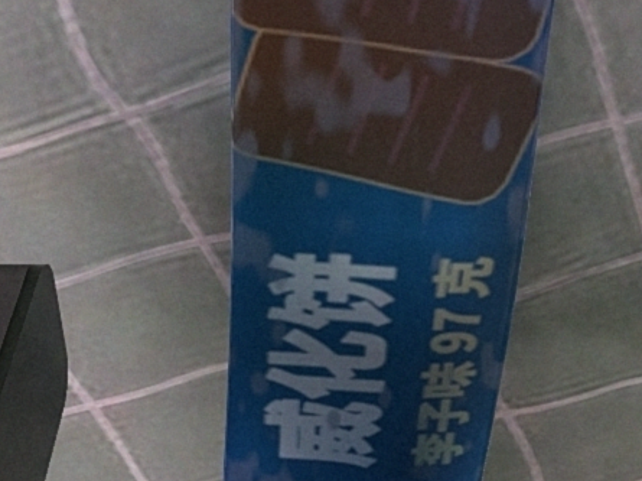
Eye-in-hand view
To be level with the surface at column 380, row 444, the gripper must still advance 5 cm.
